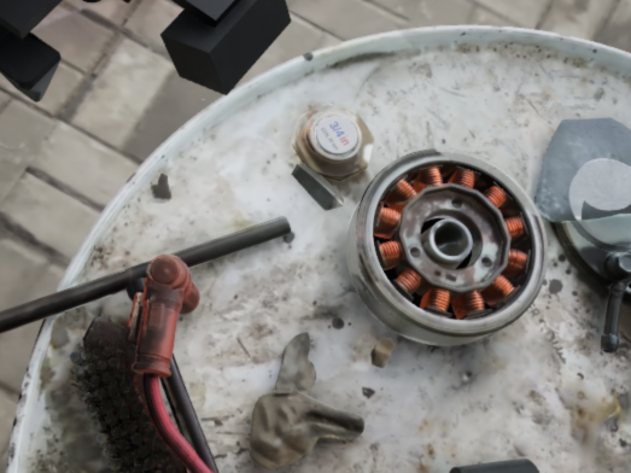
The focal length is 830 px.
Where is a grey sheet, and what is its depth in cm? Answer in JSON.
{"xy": [554, 190], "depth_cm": 54.1}
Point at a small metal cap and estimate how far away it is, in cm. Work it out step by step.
Position in the image: (326, 135)
Opposite edges: (310, 136), (361, 136)
Size in pixels = 361 − 310 = 51 px
Actual size ≈ 3.4 cm
Distance from the camera = focal length × actual size / size in pixels = 830 × 3.4 / 51 = 55.3 cm
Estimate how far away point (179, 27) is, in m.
0.30
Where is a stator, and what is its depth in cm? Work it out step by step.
Position in the image: (451, 273)
Opposite edges: (400, 157), (489, 334)
Size in pixels = √((489 − 400)² + (334 − 157)²) = 198 px
Actual size ≈ 11.5 cm
Distance from the camera = focal length × actual size / size in pixels = 830 × 11.5 / 198 = 48.2 cm
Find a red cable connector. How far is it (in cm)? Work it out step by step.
Position in the image: (153, 334)
Opposite edges: (137, 372), (182, 260)
Size in pixels = √((182 − 137)² + (372 − 260)²) = 121 px
Actual size ≈ 6.4 cm
Distance from the camera = focal length × actual size / size in pixels = 830 × 6.4 / 121 = 43.9 cm
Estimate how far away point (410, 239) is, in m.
0.48
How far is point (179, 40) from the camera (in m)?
0.30
